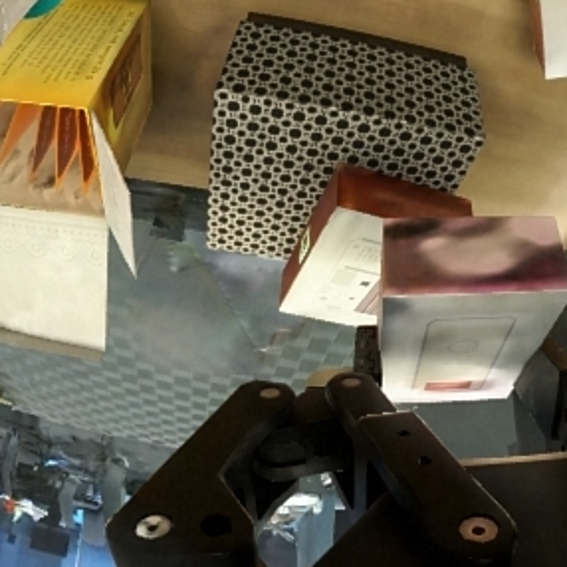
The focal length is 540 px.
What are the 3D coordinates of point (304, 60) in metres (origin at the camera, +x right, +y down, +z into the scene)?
(0.007, -0.092, 0.211)

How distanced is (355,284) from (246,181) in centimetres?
7.2

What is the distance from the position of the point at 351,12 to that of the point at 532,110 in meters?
0.11

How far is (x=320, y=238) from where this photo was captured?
229mm

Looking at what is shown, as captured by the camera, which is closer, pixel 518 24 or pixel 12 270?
pixel 518 24

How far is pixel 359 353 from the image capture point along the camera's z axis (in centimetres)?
14.3

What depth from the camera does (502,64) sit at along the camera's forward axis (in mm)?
234

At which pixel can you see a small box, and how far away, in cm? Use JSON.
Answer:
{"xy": [435, 328], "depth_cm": 13.1}

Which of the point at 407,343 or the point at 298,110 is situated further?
the point at 298,110

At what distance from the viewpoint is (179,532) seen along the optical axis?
2.95 inches

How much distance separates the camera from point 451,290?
11.8 centimetres

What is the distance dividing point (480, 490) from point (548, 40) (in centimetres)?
19.7

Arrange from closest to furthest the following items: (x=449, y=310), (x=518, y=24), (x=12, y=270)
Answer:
(x=449, y=310) < (x=518, y=24) < (x=12, y=270)

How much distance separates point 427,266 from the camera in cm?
12.3

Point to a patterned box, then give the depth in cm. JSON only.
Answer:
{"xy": [369, 92], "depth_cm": 20.7}

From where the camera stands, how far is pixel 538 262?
119 mm

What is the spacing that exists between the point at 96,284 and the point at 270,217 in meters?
0.09

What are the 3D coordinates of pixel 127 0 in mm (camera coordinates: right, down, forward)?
(-77, -129, 222)

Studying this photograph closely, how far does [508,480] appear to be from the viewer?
86 millimetres
